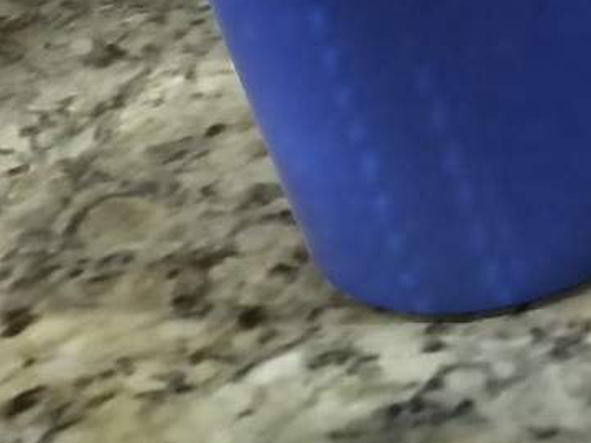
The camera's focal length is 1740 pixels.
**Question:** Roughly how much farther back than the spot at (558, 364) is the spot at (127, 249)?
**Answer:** Approximately 2.5 inches.

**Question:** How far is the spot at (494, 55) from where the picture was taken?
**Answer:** Approximately 8.9 inches.

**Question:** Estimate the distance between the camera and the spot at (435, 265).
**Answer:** Approximately 9.6 inches.

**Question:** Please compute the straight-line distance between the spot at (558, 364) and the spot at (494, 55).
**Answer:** Approximately 1.7 inches.

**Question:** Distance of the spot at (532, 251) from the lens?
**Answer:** Approximately 9.5 inches.

